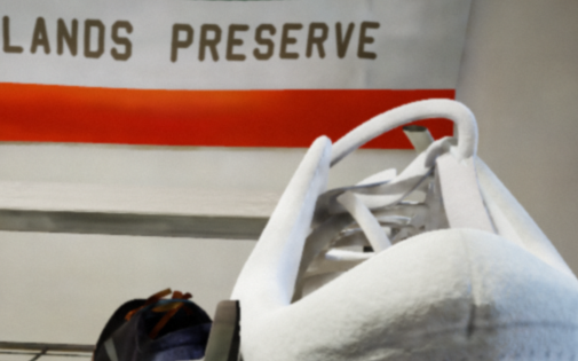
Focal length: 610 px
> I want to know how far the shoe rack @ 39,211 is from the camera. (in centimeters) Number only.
46.0
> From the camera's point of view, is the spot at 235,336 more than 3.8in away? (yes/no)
yes
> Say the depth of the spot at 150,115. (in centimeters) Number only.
124.9
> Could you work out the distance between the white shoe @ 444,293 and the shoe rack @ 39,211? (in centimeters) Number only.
42.2
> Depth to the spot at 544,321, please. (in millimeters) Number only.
99
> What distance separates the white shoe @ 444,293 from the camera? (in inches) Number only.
3.8
